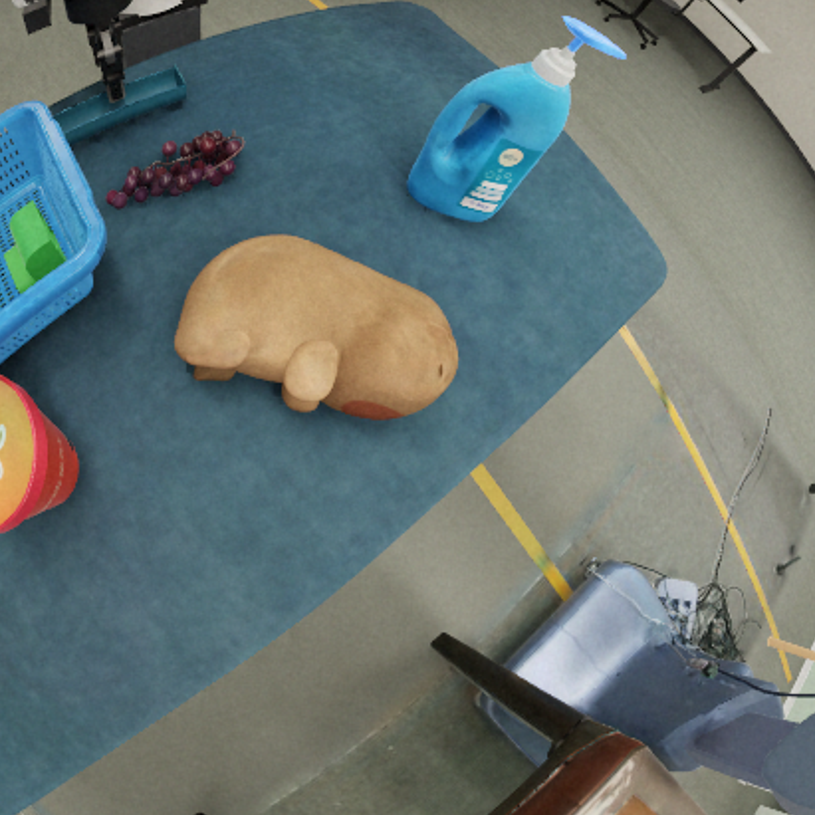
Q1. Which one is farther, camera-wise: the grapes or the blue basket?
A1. The grapes.

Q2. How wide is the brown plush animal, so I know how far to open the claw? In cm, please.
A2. 13.7 cm.

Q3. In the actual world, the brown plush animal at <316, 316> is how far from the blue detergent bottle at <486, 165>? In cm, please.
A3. 24.1 cm.

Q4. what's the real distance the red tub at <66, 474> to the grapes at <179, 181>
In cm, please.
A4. 30.8 cm.

